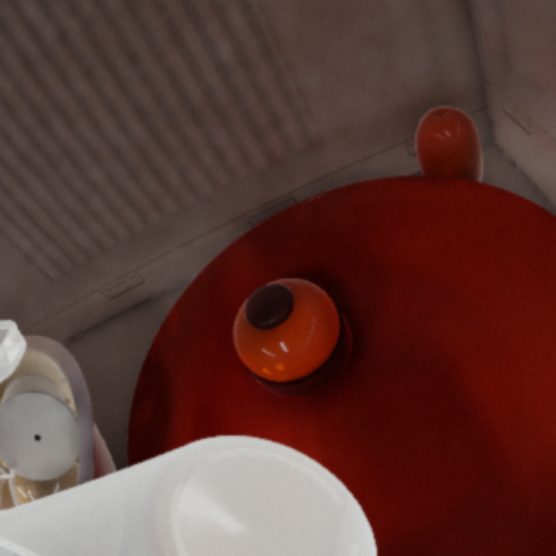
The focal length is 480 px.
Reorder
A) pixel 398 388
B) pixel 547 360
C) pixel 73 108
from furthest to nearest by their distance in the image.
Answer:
pixel 73 108 > pixel 398 388 > pixel 547 360

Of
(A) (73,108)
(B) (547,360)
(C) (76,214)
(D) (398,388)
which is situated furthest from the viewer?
(C) (76,214)

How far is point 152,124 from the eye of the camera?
0.263 meters

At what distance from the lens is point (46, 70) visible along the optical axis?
22.6 centimetres

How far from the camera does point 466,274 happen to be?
9.28 inches

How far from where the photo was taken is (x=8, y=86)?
22.7 cm

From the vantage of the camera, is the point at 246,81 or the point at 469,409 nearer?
the point at 469,409

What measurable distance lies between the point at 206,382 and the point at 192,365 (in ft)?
0.045

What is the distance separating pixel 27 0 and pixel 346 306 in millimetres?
243

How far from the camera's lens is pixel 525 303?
8.08 inches

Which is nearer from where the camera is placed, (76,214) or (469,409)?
(469,409)

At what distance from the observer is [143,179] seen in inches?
11.30

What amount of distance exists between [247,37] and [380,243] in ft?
0.454

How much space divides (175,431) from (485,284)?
0.180m

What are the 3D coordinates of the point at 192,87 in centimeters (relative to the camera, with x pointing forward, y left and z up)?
(25.0, 5.1, 10.4)

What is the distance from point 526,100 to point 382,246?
118 millimetres

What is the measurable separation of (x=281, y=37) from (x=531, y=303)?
191 millimetres

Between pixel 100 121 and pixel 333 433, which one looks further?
pixel 100 121

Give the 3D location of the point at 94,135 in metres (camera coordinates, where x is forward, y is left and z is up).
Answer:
(0.260, 0.111, 0.081)

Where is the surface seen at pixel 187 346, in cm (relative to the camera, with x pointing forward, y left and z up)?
(27.5, 5.3, -4.0)

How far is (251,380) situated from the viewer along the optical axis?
26.2 centimetres

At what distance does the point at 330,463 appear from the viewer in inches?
8.36

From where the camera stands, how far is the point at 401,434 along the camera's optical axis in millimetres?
205
